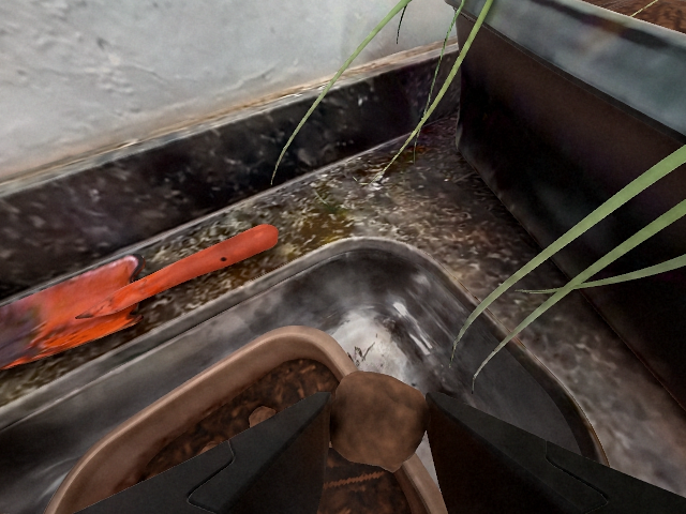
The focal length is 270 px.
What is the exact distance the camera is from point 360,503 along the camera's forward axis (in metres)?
0.196

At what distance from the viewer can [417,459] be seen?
0.539ft

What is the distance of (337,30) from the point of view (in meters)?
0.281

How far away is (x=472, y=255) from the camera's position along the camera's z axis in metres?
0.256

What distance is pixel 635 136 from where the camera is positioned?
0.418 feet

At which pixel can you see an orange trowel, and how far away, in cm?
(107, 290), 27.3 cm

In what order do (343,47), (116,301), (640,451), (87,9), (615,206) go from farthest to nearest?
(343,47), (116,301), (87,9), (640,451), (615,206)

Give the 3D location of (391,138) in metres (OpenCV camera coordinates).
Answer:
(0.073, -0.167, 0.381)

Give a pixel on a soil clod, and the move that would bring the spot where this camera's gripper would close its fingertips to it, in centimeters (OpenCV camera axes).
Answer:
[372, 423], offset (-0.1, -0.5, -1.3)

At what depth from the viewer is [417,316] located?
0.351m

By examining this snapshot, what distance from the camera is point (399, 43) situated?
1.053 feet

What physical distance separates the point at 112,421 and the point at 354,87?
42.8 cm

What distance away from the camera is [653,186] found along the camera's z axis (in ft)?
0.425

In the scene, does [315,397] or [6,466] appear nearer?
[315,397]

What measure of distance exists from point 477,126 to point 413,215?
0.386 ft

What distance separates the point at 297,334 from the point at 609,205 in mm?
206

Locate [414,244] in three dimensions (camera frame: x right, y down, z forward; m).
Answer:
(0.075, -0.013, 0.271)

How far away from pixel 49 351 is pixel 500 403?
15.67 inches

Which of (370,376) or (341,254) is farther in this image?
(341,254)
